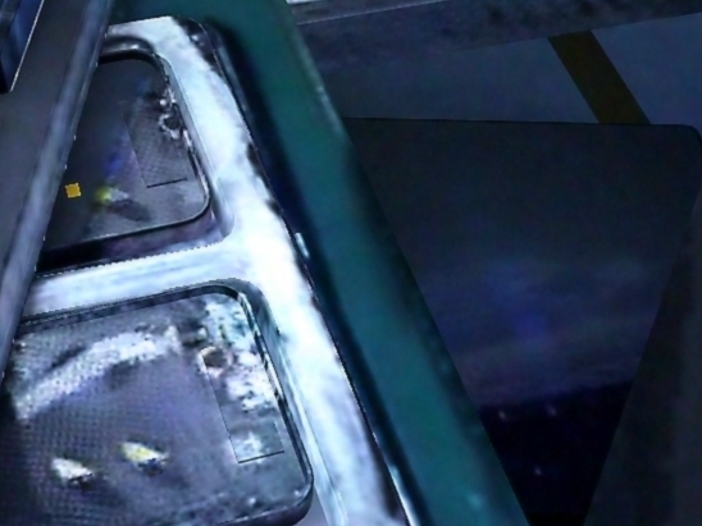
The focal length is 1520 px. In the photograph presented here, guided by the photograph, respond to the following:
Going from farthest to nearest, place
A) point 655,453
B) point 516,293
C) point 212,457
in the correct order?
point 516,293, point 655,453, point 212,457

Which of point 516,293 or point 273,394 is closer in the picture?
point 273,394

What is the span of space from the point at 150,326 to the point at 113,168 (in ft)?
0.18

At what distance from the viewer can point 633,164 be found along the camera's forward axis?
1.36 metres

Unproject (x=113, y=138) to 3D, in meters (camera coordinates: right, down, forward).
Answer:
(-0.066, -0.034, 0.417)

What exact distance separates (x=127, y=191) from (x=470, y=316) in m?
0.85

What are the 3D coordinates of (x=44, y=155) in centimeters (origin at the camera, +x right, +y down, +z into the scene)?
(-7.8, -2.7, 38.4)

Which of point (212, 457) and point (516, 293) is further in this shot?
point (516, 293)

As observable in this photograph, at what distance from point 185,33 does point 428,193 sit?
88.7 cm

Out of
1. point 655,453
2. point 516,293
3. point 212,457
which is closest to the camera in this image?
point 212,457

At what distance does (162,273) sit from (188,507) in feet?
0.23

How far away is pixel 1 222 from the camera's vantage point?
0.36 meters

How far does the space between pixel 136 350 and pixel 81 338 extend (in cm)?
1.4

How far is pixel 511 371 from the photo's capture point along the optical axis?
3.949 ft

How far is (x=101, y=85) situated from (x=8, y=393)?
4.25 inches

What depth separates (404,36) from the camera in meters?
0.77

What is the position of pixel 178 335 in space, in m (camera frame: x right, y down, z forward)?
(-0.043, 0.018, 0.375)

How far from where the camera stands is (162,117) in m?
0.42

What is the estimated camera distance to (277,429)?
35.9 centimetres

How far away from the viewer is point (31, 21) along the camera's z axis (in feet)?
1.41

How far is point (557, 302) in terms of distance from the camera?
125.3cm

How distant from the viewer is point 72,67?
407 mm
